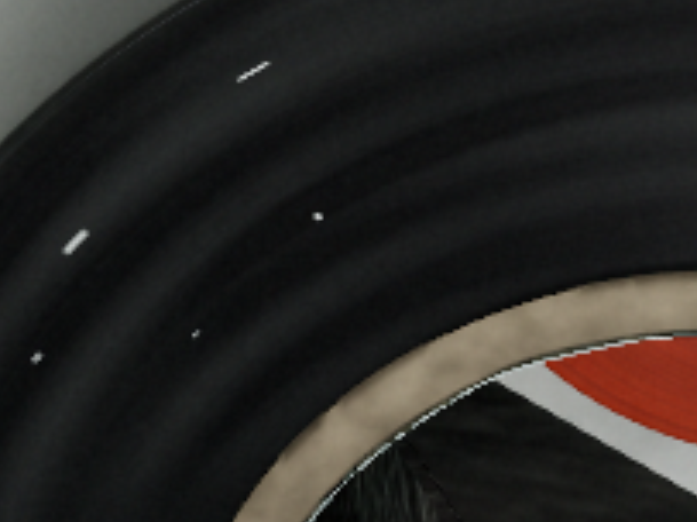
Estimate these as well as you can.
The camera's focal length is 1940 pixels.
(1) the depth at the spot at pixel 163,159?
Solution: 6.7 cm
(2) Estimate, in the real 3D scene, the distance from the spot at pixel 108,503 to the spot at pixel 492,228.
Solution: 1.8 cm
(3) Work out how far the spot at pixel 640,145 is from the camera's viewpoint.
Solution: 6.9 cm
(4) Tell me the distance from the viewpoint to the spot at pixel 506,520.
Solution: 7.0 cm
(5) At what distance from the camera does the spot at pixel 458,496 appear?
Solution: 7.2 cm
